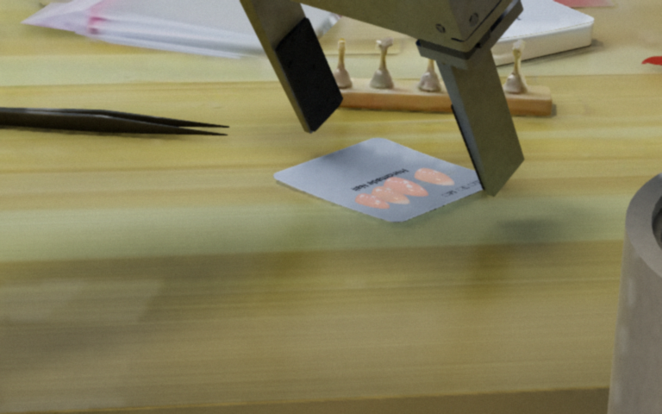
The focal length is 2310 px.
How far off is the white nail display card at pixel [407, 190] from the black tweezers at pixel [98, 122], in mm? Leave out the unit. Answer: 152
distance from camera to the spot at [640, 37], in mm? Leave out the unit. Answer: 1222
how far the nail holder at pixel [380, 76] from the spot at [321, 407]
Answer in mm. Leave out the unit. Answer: 314
how far is it the spot at [410, 138] to the spot at [95, 189]
Answer in mm. Leave out the unit. Answer: 159
Between the spot at [0, 57] and the spot at [39, 23], what's the distance, in mm? Leave out the unit. Answer: 47
What's the distance to the nail holder at pixel [380, 76] from the camera position, in mm? Leave out the unit. Answer: 1098
Which sits closer to the camera, the white nail display card at pixel [407, 190] or the spot at [0, 57], in this frame? Answer: white nail display card at pixel [407, 190]
Depth estimate for the black tweezers at pixel [98, 122], please. Answer in mm. Leave out the unit. Answer: 1049
